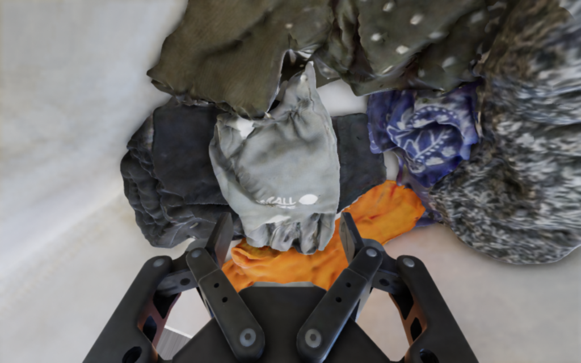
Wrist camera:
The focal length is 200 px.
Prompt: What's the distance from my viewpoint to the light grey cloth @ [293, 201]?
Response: Approximately 15.9 centimetres.

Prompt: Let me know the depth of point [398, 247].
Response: Approximately 23.6 centimetres.

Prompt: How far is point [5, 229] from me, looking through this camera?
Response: Approximately 11.0 centimetres.

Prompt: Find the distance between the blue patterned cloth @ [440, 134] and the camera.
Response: Approximately 14.3 centimetres.

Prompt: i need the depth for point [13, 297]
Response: Approximately 15.0 centimetres.

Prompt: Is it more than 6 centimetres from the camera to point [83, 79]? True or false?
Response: True.

